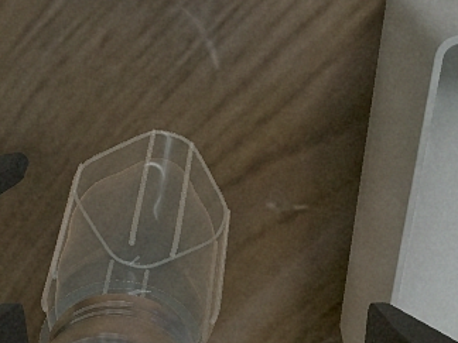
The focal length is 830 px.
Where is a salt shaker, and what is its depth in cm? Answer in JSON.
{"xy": [137, 227], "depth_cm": 19.5}
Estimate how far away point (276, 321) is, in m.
0.280
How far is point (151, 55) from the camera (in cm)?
23.5
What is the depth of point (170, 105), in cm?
24.2
